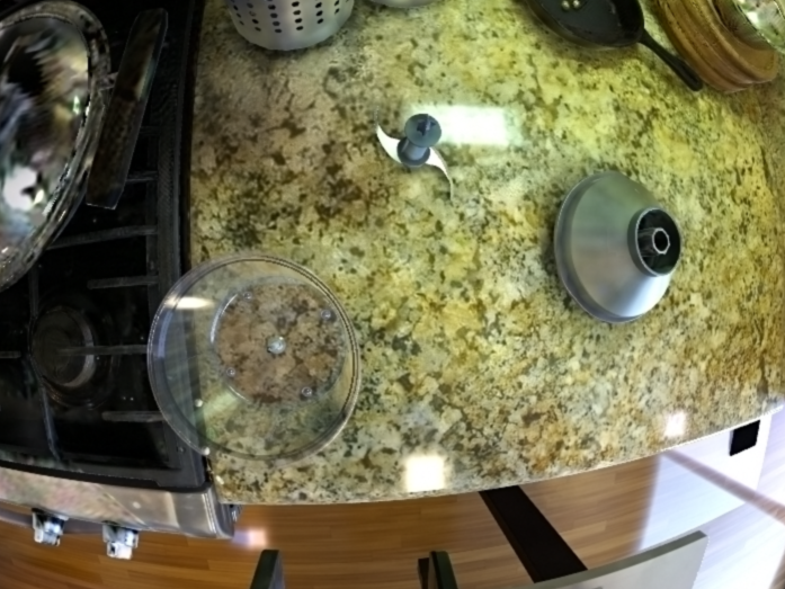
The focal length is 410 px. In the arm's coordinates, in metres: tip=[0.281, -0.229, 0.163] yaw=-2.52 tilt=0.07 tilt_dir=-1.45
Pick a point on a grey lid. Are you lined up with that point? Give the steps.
Grey lid: pixel (631, 246)
Going straight down, the gripper lands at: (351, 405)
Offset right in the image ≈ 0.212 m
Offset up in the image ≈ 0.135 m
Image right, in the arm's axes = (cos(yaw), sin(yaw)) = (cos(-2.52), sin(-2.52)) = (-0.813, -0.582)
Image up, in the arm's axes = (-sin(yaw), cos(yaw)) = (0.582, -0.813)
Move = offset right · image right + offset up · image up = 0.212 · (-0.813, -0.582) + 0.135 · (0.582, -0.813) = (-0.094, -0.233) m
Target = tip + move = (0.281, -0.229) + (-0.094, -0.233) = (0.187, -0.462) m
Distance to move = √((-0.094)² + (-0.233)²) = 0.251 m
Lined up (within 0.02 m)? 0.251 ≥ 0.02, so no
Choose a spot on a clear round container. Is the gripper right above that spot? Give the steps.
Clear round container: pixel (295, 372)
Going straight down, the gripper lands at: (351, 405)
Offset right in the image ≈ -0.047 m
Offset up in the image ≈ 0.030 m
Image right, in the arm's axes = (cos(yaw), sin(yaw)) = (cos(-2.52), sin(-2.52)) = (-0.813, -0.582)
Image up, in the arm's axes = (-sin(yaw), cos(yaw)) = (0.582, -0.813)
Move = offset right · image right + offset up · image up = -0.047 · (-0.813, -0.582) + 0.030 · (0.582, -0.813) = (0.056, 0.003) m
Target = tip + move = (0.281, -0.229) + (0.056, 0.003) = (0.337, -0.226) m
Distance to move = √(0.056² + 0.003²) = 0.056 m
Lined up (within 0.02 m)? 0.056 ≥ 0.02, so no
